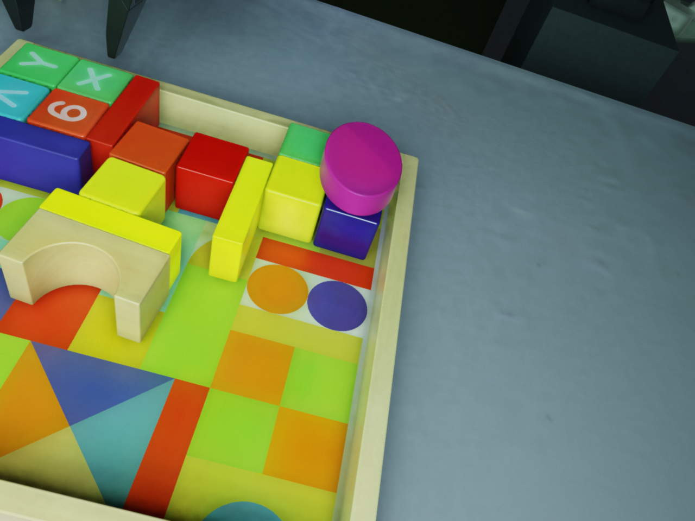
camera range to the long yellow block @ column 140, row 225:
10.4in.
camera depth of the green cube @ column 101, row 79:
12.6in.
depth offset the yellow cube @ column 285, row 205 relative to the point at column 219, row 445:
2.4in.
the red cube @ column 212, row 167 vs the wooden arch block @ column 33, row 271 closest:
The wooden arch block.
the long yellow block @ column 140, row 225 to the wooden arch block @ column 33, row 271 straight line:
1.8in.
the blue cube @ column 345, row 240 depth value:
12.3in.
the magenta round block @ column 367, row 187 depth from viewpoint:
11.5in.
